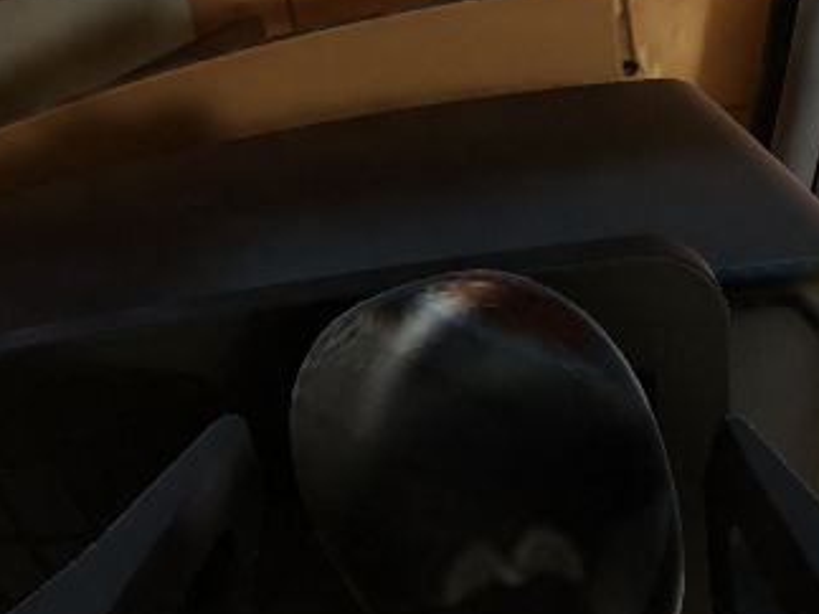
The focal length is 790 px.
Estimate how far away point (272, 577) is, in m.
0.137
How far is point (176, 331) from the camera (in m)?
0.110
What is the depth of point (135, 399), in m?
0.116
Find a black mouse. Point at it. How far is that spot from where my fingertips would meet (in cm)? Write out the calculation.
Where the fingertips would meet: at (481, 445), depth ~ 10.9 cm
Black mouse: at (554, 559), depth ~ 9.2 cm
Forward = object depth - fingertip depth = 9.2 - 10.9 = -1.7 cm
Right of the fingertips ~ 0.9 cm
Down from the fingertips ~ 1.2 cm
Total distance = sqrt(forward**2 + right**2 + down**2) = sqrt((-1.7)**2 + 0.9**2 + 1.2**2) = 2.3 cm
